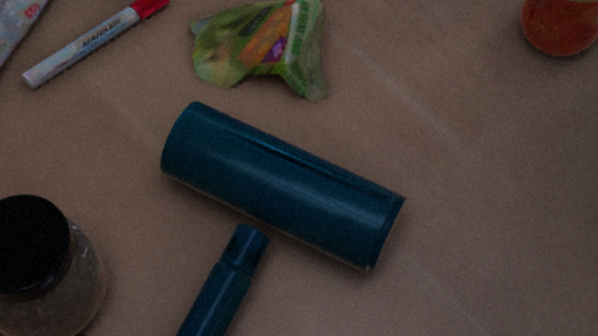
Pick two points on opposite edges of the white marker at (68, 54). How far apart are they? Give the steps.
True span ≈ 11.1 cm
Edges: (25, 82), (136, 12)
Span in pixels = √((136 − 25)² + (82 − 12)²) = 131 px
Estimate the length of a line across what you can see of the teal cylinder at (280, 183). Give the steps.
True span ≈ 17.5 cm
Edges: (170, 131), (389, 236)
Span in pixels = √((389 − 170)² + (236 − 131)²) = 243 px
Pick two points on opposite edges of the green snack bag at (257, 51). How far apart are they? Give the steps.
True span ≈ 11.0 cm
Edges: (192, 56), (321, 48)
Span in pixels = √((321 − 192)² + (56 − 48)²) = 129 px
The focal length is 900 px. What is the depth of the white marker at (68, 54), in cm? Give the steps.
Depth = focal length × true span / span in pixels = 900 × 11.1 / 131 = 76.3 cm
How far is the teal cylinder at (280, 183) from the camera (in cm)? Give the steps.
Depth = focal length × true span / span in pixels = 900 × 17.5 / 243 = 64.8 cm
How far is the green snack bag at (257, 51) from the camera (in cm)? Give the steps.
Depth = focal length × true span / span in pixels = 900 × 11.0 / 129 = 76.7 cm
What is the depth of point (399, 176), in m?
0.708
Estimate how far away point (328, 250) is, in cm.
64.0
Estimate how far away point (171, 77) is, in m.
0.758
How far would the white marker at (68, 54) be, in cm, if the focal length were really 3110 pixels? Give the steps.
Depth = focal length × true span / span in pixels = 3110 × 11.1 / 131 = 263.5 cm
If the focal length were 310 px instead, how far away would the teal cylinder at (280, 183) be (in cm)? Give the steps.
Depth = focal length × true span / span in pixels = 310 × 17.5 / 243 = 22.3 cm
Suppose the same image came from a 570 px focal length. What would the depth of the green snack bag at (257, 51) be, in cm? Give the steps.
Depth = focal length × true span / span in pixels = 570 × 11.0 / 129 = 48.6 cm
